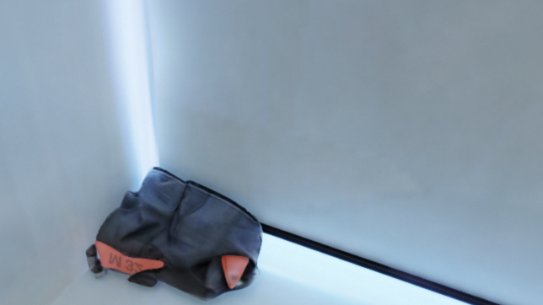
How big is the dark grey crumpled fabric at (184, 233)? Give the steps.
Actual span ≈ 24.2 cm
Edges: (106, 218), (260, 249)
Span in pixels = sqrt((260 - 106)^2 + (249 - 218)^2) = 157 px
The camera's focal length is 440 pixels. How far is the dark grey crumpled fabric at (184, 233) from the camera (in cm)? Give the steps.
Depth = focal length * actual span / span in pixels = 440 * 24.2 / 157 = 67.8 cm
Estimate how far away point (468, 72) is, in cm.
47.9
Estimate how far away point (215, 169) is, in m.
0.706
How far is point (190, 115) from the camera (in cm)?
67.0
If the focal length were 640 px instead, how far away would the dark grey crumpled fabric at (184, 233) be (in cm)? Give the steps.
Depth = focal length * actual span / span in pixels = 640 * 24.2 / 157 = 98.6 cm
